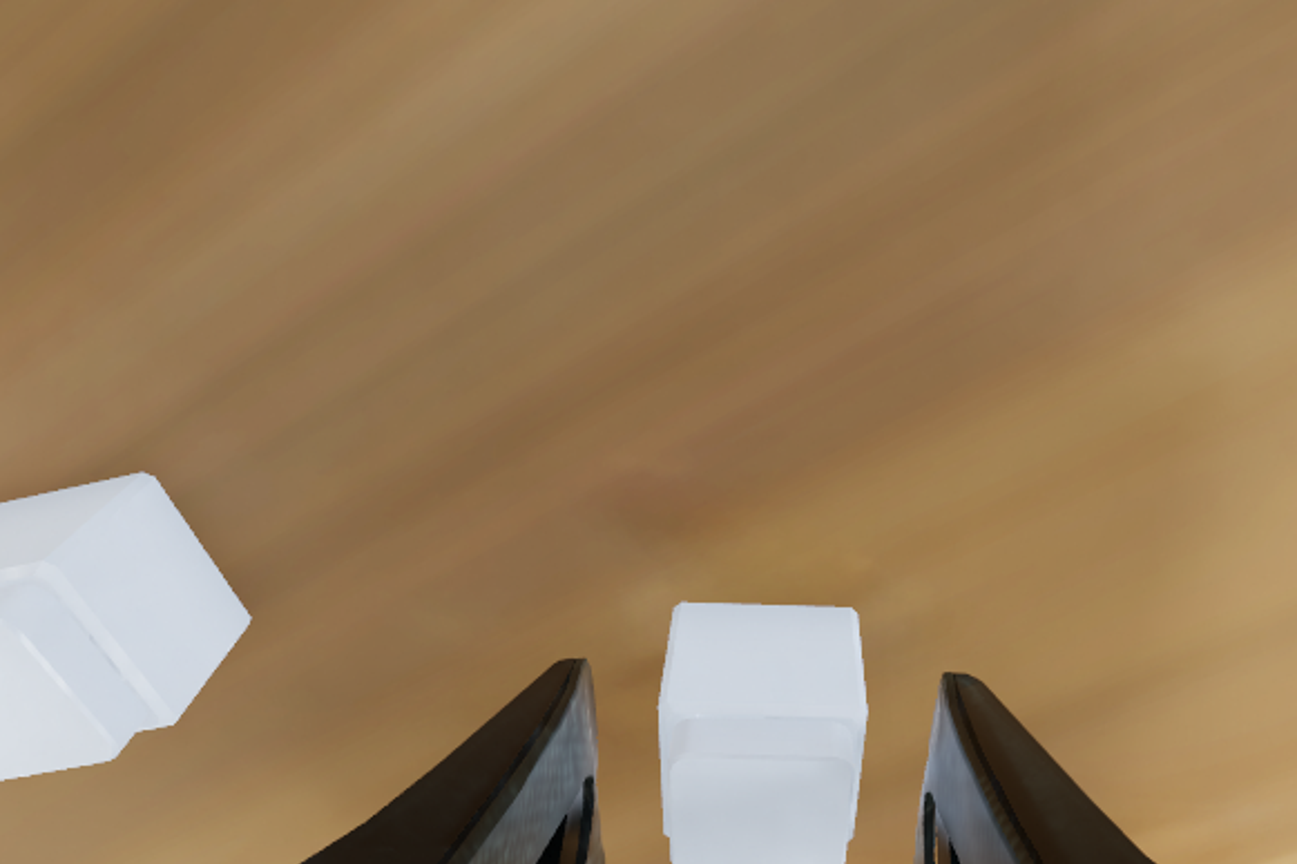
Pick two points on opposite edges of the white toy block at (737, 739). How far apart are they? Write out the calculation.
Physical size ≈ 2.0 cm
Opposite edges: (659, 737), (863, 743)
Size in the image = √((863 − 659)² + (743 − 737)²) = 204 px
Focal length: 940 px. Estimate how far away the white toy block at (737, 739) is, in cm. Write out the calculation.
Depth = focal length × physical size / size in the image = 940 × 2.0 / 204 = 9.2 cm
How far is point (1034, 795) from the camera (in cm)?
7.4
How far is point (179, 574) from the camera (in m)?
0.094
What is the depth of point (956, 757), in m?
0.083
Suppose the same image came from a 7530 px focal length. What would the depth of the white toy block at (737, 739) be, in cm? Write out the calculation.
Depth = focal length × physical size / size in the image = 7530 × 2.0 / 204 = 73.8 cm
